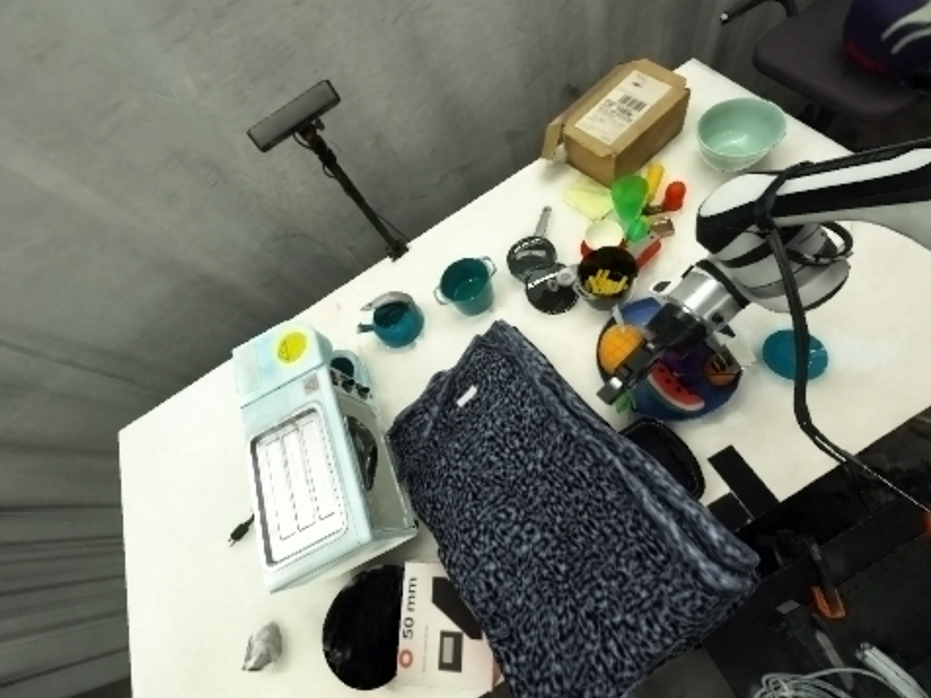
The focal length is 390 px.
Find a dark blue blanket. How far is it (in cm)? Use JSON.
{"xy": [554, 507], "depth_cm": 56.4}
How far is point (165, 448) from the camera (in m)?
0.98
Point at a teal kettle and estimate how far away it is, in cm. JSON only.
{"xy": [386, 323], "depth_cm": 95.2}
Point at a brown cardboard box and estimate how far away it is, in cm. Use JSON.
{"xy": [601, 130], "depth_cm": 86.5}
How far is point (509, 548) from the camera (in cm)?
58.1
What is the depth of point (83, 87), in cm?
68.9
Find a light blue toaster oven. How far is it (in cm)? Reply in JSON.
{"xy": [331, 382], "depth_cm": 69.4}
